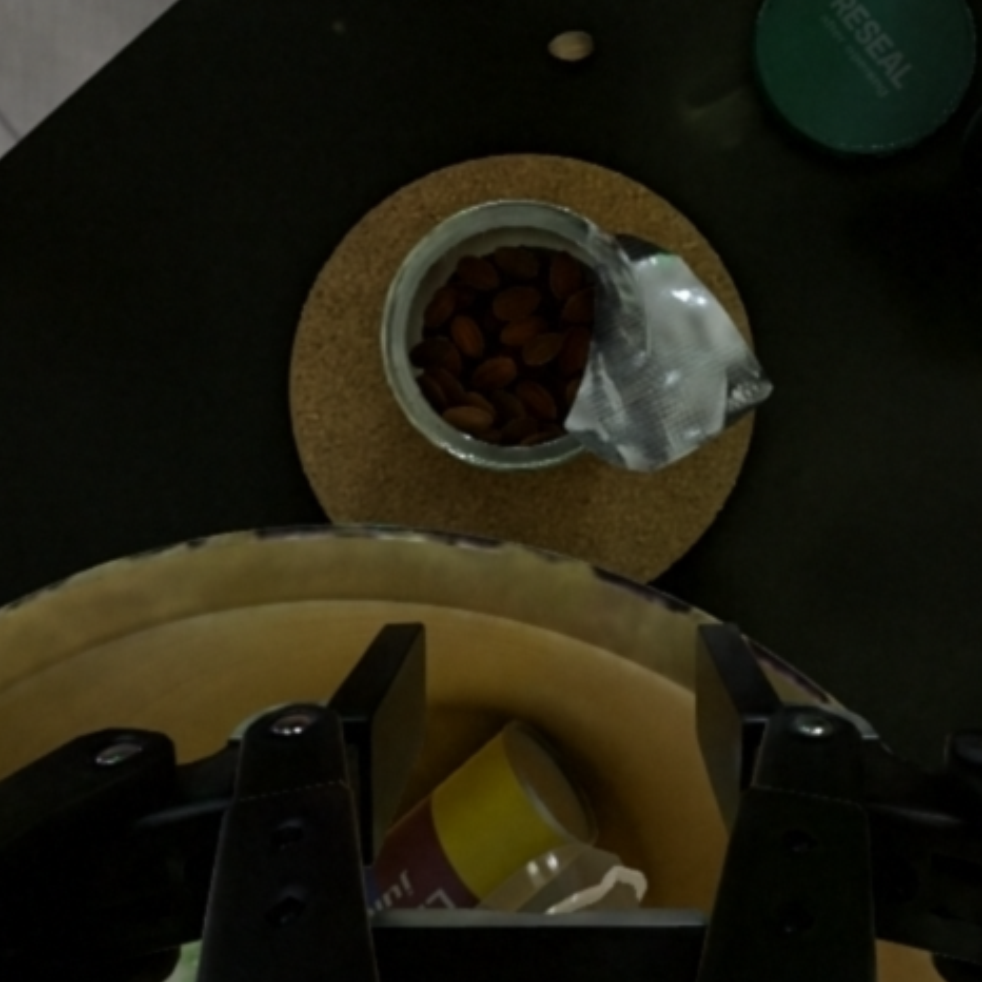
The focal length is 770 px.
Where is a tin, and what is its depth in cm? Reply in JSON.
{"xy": [513, 336], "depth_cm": 26.9}
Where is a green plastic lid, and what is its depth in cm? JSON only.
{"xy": [898, 41], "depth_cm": 30.6}
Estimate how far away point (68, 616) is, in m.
0.156
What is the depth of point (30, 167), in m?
0.313
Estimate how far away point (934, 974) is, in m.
0.167
